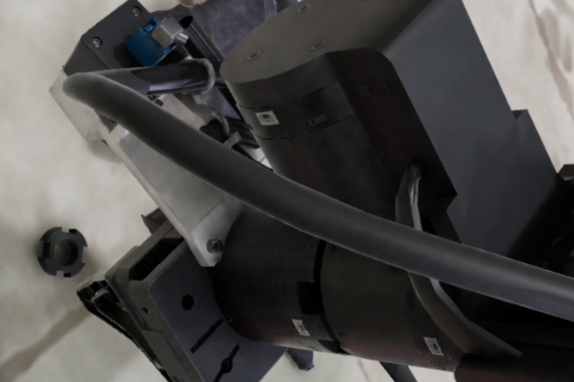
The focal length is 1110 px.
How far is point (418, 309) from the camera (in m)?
0.334
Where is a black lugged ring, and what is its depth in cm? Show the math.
Location: (77, 249)
Endpoints: (43, 249), (83, 254)
Size in pixels = sqrt((83 - 43)^2 + (254 - 249)^2) = 40 px
Physical size: about 2.0 cm
Distance from the camera = focal length * physical size / size in pixels = 1110 * 2.0 / 40 = 55.5 cm
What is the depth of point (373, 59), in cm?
29.1
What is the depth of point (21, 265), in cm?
52.8
